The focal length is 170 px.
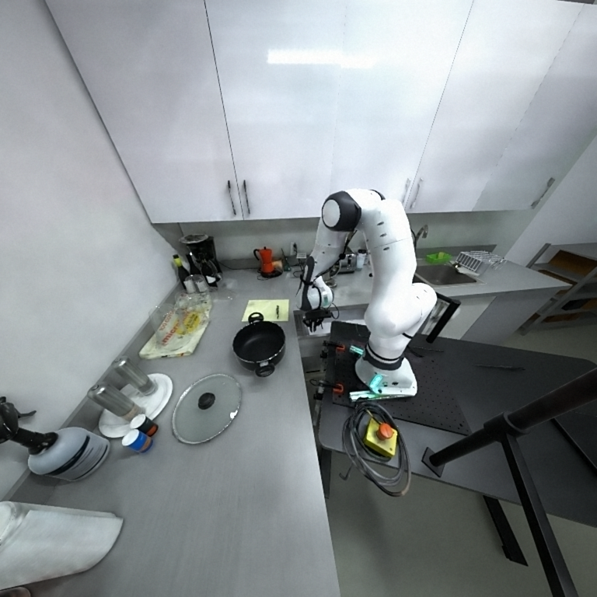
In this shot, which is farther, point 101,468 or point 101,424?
point 101,424

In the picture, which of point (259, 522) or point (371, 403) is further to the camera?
point (371, 403)

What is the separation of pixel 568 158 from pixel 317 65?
1677mm

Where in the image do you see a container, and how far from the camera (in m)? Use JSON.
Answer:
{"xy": [83, 445], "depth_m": 0.496}

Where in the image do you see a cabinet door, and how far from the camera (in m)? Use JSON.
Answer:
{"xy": [161, 128], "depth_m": 0.787}

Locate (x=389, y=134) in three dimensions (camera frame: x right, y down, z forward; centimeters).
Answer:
(48.0, -86.0, 91.0)

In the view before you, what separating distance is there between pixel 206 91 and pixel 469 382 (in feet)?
5.446

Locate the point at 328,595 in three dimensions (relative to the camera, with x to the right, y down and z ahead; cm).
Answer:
(6.5, 64.4, 37.5)

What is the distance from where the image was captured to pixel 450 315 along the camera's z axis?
77.2 cm

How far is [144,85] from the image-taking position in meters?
0.710

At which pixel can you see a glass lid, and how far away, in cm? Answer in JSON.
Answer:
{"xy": [190, 415], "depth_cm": 62.4}

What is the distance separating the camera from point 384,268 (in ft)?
1.488

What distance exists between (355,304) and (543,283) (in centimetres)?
160.0

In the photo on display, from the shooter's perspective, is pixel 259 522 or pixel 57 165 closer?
pixel 259 522

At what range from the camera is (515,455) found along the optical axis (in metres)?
0.302

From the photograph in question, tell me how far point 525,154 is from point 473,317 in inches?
44.69

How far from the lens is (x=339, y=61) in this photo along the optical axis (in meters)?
0.743

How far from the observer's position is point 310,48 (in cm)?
71.2

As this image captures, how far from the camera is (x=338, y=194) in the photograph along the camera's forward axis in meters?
0.454

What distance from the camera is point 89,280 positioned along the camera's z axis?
0.656 m
